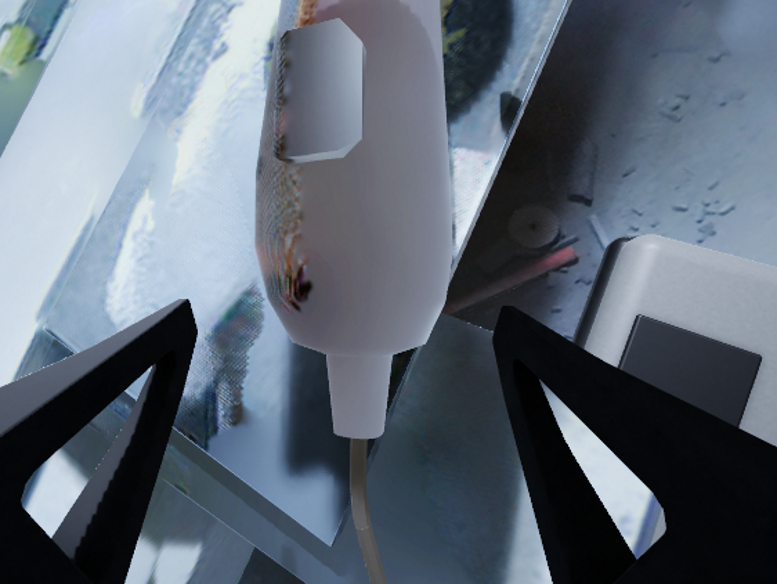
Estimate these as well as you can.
The camera depth at the spot at pixel [170, 144] is 22 centimetres.
The camera depth at the spot at pixel [452, 187] is 17 centimetres.
The camera depth at the spot at pixel [279, 213] is 11 centimetres.
The arm's lateral step to align the jaws with the spot at pixel [452, 187] is 4 centimetres right.
